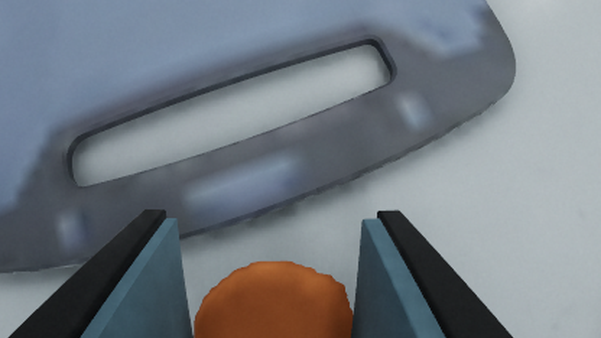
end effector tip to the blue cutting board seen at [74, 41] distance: 124mm
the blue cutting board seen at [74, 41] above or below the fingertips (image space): above
